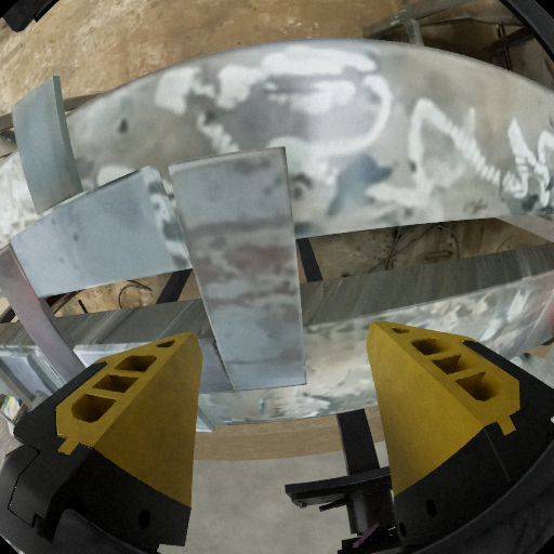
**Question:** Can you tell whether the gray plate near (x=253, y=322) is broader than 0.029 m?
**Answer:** yes

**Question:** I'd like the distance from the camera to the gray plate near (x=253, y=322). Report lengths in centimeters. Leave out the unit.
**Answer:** 11.4

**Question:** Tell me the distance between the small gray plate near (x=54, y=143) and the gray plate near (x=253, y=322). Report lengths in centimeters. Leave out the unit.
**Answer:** 11.7

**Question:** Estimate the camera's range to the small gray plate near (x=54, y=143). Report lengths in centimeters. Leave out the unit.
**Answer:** 6.7

